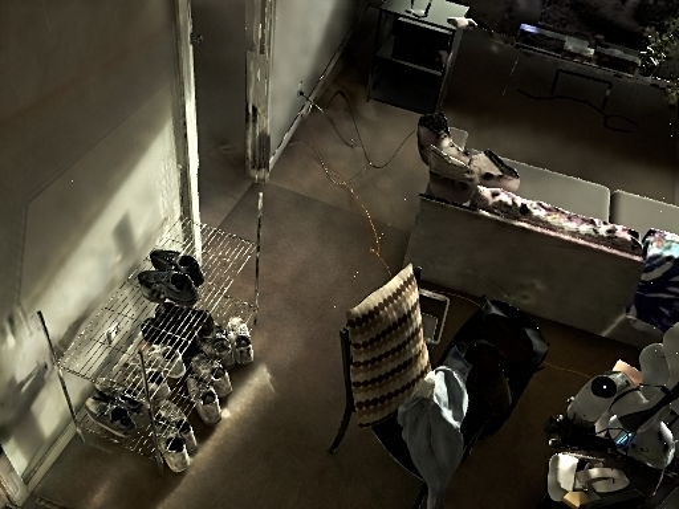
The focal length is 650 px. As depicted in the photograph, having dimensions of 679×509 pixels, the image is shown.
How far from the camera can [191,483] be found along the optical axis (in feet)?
9.116

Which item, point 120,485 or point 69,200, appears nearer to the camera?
point 69,200

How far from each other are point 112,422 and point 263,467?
0.679m

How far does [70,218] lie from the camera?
2.340m

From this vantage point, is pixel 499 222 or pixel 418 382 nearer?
pixel 418 382

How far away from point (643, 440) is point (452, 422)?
65.2 centimetres

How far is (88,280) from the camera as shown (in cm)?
259.3

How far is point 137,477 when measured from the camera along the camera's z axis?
276.9 cm

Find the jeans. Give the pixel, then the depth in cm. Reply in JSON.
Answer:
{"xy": [429, 436], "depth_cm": 241.7}

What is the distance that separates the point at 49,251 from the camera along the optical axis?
228.8cm

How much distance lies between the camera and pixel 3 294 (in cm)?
213.1

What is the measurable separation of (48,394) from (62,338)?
0.803ft

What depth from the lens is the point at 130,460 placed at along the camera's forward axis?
2.818 meters

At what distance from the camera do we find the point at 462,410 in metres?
2.481

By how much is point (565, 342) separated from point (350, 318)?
1764 millimetres

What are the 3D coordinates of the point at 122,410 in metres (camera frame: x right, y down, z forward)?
(-0.913, 0.656, 2.720)

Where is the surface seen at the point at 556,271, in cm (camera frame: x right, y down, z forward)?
(105.0, 8.0, 312.7)

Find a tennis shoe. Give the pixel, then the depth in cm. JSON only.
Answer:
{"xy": [206, 408], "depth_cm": 289.6}

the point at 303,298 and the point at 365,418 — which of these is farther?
the point at 303,298
